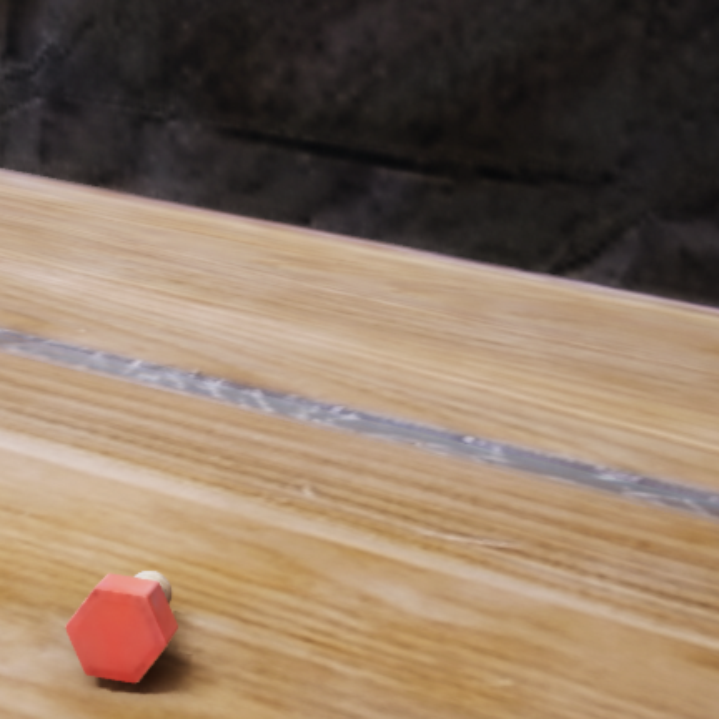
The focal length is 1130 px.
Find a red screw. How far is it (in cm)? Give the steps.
Location: (125, 644)
Opposite edges: (88, 597), (161, 653)
Apparent span = sqrt((161 - 88)^2 + (653 - 597)^2) = 92 px
Real span ≈ 2.2 cm
Depth = focal length * real span / apparent span = 1130 * 2.2 / 92 = 27.0 cm
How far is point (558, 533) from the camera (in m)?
0.367
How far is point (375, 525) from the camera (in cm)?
35.9
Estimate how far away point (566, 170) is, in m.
0.659
